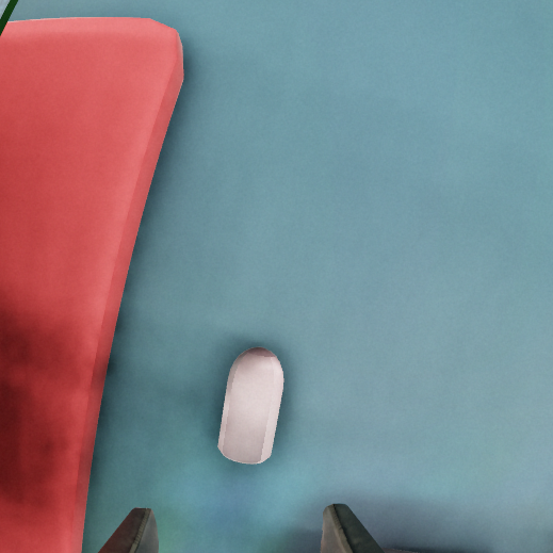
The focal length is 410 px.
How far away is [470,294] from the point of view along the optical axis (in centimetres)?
12.7

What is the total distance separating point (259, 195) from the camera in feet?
0.42

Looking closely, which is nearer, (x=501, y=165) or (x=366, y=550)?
(x=366, y=550)

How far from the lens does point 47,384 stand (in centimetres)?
11.0

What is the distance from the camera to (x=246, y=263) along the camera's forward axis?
127 mm

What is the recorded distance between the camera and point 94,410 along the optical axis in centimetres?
11.8

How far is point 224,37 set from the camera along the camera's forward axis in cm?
13.0

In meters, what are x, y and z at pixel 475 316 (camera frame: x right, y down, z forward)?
(0.067, 0.012, 0.126)

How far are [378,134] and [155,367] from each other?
0.349ft

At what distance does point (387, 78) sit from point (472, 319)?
0.286 feet

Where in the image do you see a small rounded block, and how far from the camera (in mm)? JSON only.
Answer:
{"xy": [255, 386], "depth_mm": 111}

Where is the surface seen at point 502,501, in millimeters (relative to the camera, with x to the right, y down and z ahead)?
(89, 83, 124)

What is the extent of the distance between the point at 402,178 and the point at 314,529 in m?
0.12

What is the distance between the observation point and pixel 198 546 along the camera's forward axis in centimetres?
12.3

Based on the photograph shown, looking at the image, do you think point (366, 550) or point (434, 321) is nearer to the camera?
point (366, 550)

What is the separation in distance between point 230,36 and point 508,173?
0.361ft

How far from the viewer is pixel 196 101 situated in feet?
0.42
